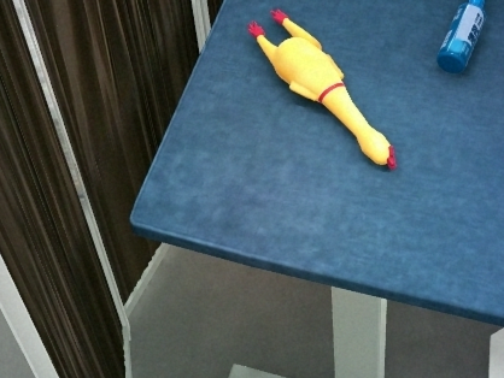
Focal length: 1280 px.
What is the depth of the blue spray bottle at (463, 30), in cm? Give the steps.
Real size ~ 11.2 cm
Opposite edges: (446, 72), (475, 5)
Apparent size = sqrt((475 - 446)**2 + (72 - 5)**2) = 73 px
Distance = focal length * real size / apparent size = 1280 * 11.2 / 73 = 196.4 cm
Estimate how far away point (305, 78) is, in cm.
183.8
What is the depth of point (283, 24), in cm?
192.2
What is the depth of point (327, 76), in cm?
183.2
